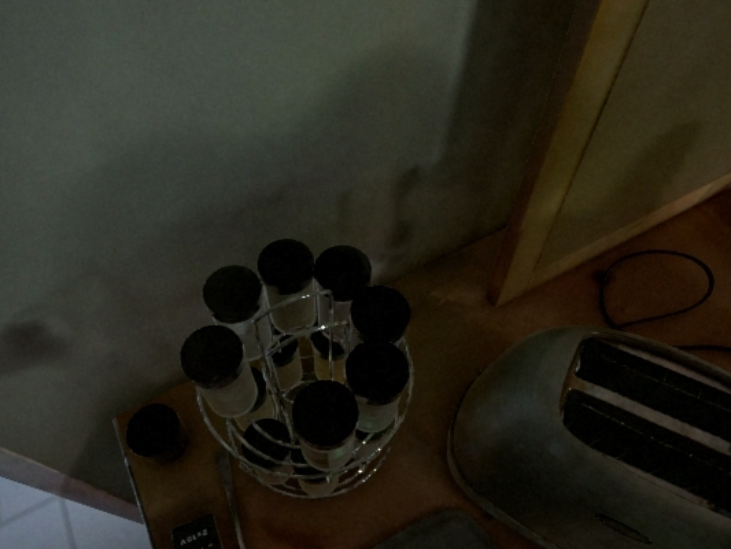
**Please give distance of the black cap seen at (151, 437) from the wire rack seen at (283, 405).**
~18.7 cm

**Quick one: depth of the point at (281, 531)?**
It's roughly 50.4 cm from the lens.

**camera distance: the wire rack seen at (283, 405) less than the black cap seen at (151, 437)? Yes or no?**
yes

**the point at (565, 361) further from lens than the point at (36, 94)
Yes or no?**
yes

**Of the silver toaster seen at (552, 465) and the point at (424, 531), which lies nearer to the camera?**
It looks like the silver toaster seen at (552, 465) is nearer.

